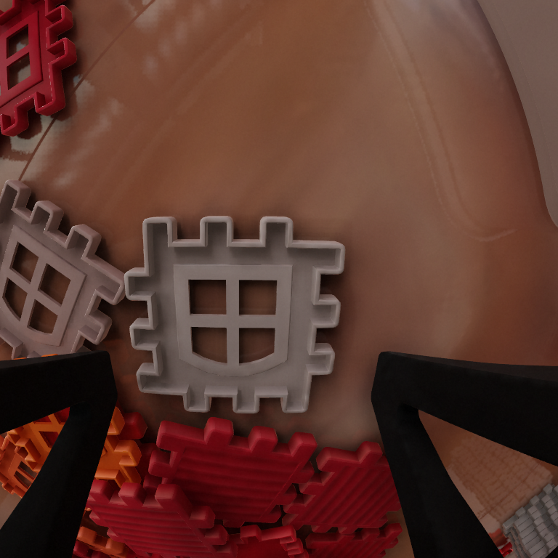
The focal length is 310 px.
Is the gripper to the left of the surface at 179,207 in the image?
no
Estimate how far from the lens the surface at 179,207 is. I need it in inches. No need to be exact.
3 inches, roughly.
